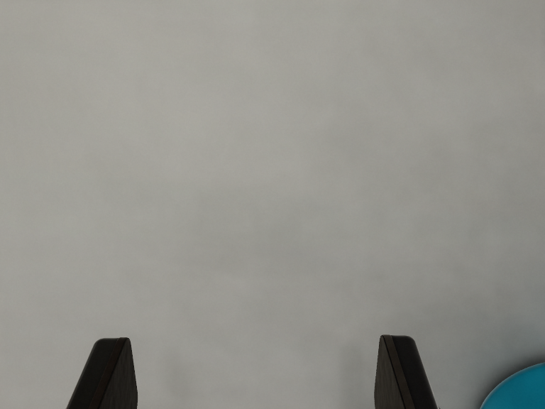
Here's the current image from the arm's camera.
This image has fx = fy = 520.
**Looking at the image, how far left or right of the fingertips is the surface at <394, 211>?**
Just about 0.044 meters to the right.

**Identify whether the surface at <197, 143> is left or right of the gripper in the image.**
The surface at <197, 143>? left.

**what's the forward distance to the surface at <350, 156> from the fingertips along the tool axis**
Roughly 0.054 meters ahead of the tips.

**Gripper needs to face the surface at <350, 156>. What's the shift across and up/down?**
Shift 0.028 meters to the right and 0.033 meters up.

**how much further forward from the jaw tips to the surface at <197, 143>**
Approx. 0.055 meters.

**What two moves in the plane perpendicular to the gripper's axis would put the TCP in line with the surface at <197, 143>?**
To center the surface at <197, 143> on the tool axis, the gripper moves 0.019 meters to the left and 0.037 meters up.

